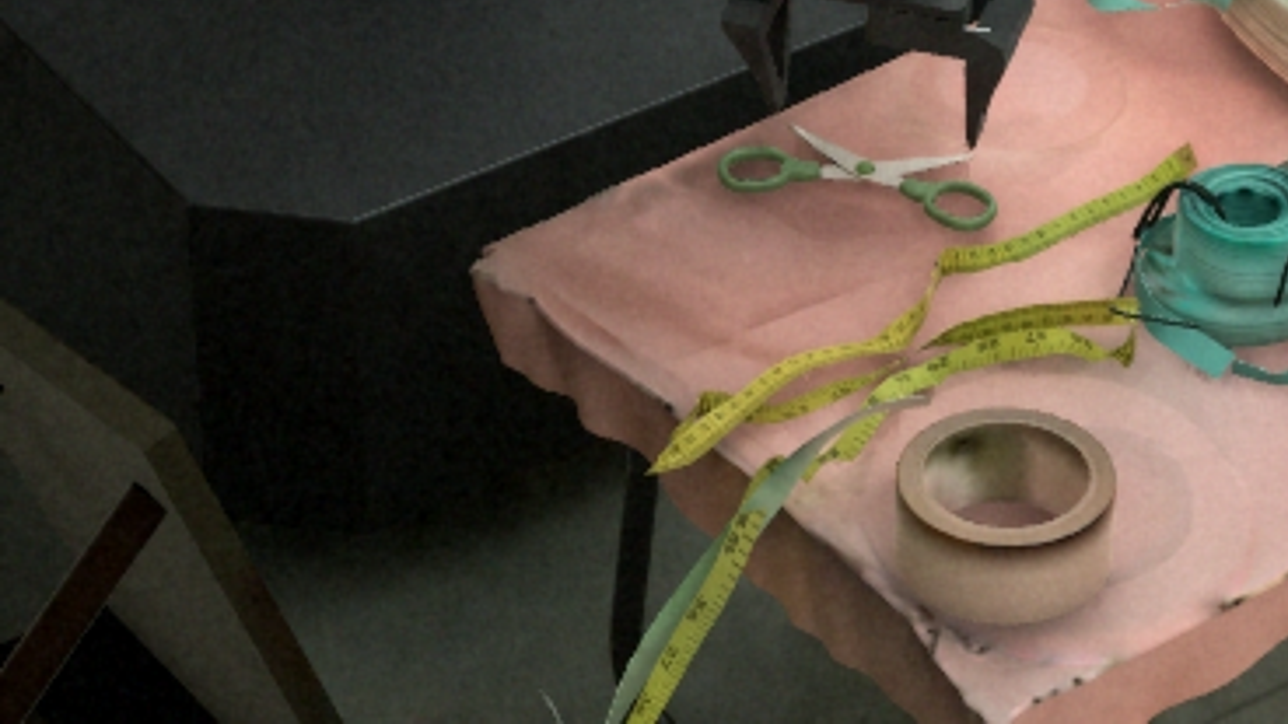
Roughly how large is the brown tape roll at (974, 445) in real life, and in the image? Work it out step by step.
True span ≈ 10.1 cm
Edges: (896, 514), (1116, 514)
Apparent span = 1116 − 896 = 220 px
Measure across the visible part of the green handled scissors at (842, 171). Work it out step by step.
True span ≈ 13.8 cm
Edges: (728, 151), (993, 198)
Apparent span = √((993 − 728)² + (198 − 151)²) = 269 px
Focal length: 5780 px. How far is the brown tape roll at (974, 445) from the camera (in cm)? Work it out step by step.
Distance from the camera = focal length × true span / apparent span = 5780 × 10.1 / 220 = 265.4 cm
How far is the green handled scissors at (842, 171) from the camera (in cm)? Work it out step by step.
Distance from the camera = focal length × true span / apparent span = 5780 × 13.8 / 269 = 296.5 cm
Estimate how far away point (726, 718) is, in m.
3.039
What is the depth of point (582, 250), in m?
2.869
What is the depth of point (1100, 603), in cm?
265.7
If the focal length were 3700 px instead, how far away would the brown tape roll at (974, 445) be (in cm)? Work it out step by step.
Distance from the camera = focal length × true span / apparent span = 3700 × 10.1 / 220 = 169.9 cm
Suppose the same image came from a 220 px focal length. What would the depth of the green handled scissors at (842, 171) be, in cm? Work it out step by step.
Distance from the camera = focal length × true span / apparent span = 220 × 13.8 / 269 = 11.3 cm
